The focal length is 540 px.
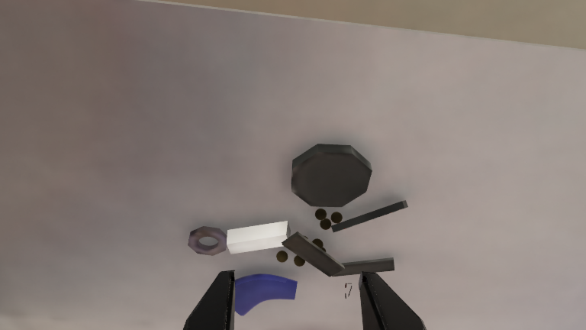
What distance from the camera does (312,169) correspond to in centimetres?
14.1

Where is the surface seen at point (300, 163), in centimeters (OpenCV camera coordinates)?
(0.2, 0.0, 14.0)

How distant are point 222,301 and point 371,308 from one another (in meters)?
0.032

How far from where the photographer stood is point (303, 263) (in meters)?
0.169

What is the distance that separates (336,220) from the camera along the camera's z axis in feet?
0.510

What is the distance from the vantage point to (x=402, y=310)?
11.3 centimetres

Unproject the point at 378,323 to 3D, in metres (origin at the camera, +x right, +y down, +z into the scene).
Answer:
(0.017, 0.032, 0.111)

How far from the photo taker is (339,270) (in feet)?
0.557

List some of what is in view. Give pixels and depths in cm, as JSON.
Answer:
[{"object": "blue-purple curved block", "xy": [248, 292], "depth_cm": 17.1}, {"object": "white rectangular block", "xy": [259, 234], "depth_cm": 15.8}, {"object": "washer", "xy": [198, 233], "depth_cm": 15.9}, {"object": "dark grey cover", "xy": [337, 167], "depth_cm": 14.1}]

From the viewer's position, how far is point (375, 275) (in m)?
0.126

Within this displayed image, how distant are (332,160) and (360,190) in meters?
0.014

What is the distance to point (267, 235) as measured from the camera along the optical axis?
157 mm

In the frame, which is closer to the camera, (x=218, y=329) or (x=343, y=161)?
(x=218, y=329)

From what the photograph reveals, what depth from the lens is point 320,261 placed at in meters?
0.165

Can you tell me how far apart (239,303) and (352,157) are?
6.4cm

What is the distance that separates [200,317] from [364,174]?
0.059 m

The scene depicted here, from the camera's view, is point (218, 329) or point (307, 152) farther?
point (307, 152)

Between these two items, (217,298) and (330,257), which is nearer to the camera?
(217,298)
